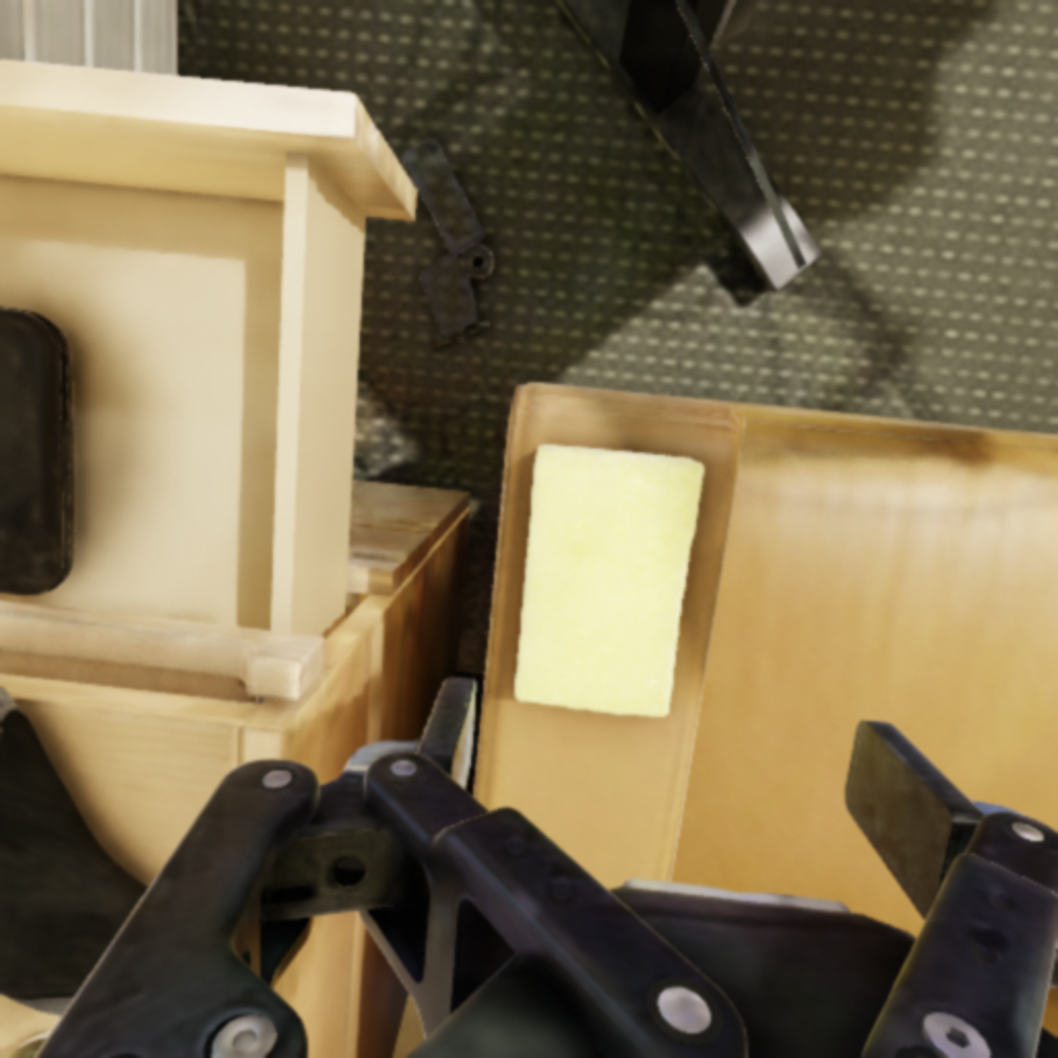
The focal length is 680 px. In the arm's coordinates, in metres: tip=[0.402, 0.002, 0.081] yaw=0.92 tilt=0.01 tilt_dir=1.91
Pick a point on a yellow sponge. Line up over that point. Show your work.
Yellow sponge: pixel (612, 544)
Going straight down, the gripper lands at: (614, 582)
Gap right in the image ≈ -0.002 m
Gap up in the image ≈ 0.016 m
Image right, in the arm's axes = (cos(yaw), sin(yaw)) = (cos(0.92), sin(0.92)) = (0.606, 0.796)
Image up, in the arm's axes = (-sin(yaw), cos(yaw)) = (-0.796, 0.606)
Move = gap right · image right + gap up · image up = -0.002 · (0.606, 0.796) + 0.016 · (-0.796, 0.606) = (-0.014, 0.008) m
Target = tip + move = (0.402, 0.002) + (-0.014, 0.008) = (0.388, 0.010) m
Length of the move = √((-0.014)² + 0.008²) = 0.016 m
Lined up to begin with (within 0.02 m)? 0.016 < 0.02, so yes
